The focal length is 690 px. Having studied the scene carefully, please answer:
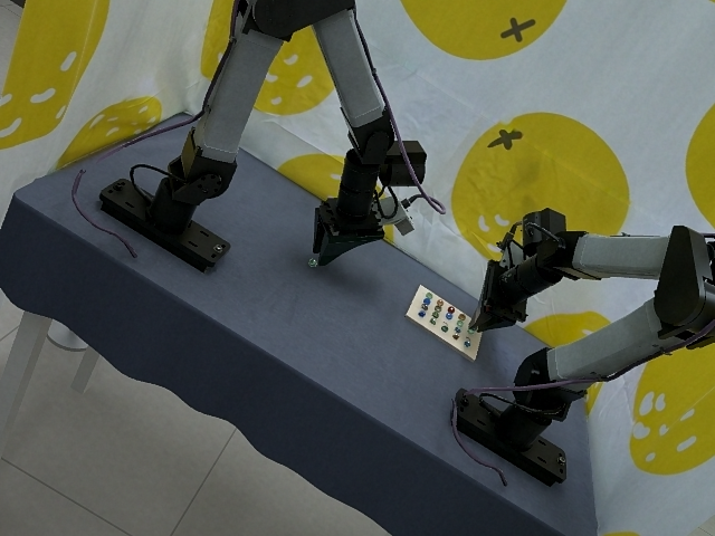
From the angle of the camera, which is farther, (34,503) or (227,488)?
(227,488)

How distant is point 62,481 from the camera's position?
4.871 ft

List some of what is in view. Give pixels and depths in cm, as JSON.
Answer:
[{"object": "light wood board", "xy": [411, 310], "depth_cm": 123.8}]

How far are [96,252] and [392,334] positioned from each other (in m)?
0.49

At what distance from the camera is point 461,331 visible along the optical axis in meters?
1.27

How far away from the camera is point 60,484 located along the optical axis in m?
1.48

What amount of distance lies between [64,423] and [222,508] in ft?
1.36

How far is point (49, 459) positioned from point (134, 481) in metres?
0.19

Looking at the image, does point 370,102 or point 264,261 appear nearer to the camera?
point 370,102

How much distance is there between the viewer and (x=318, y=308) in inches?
43.93

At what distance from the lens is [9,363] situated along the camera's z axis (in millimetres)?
1170

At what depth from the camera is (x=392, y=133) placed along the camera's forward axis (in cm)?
102.4

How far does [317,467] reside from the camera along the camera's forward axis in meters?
1.02

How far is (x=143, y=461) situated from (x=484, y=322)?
90.5 centimetres

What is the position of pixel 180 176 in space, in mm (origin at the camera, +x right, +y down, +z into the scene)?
(-260, -134, 1017)

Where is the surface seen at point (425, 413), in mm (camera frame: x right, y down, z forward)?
(102, 220, 1045)

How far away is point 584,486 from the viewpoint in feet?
3.63

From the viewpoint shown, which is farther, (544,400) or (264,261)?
(264,261)
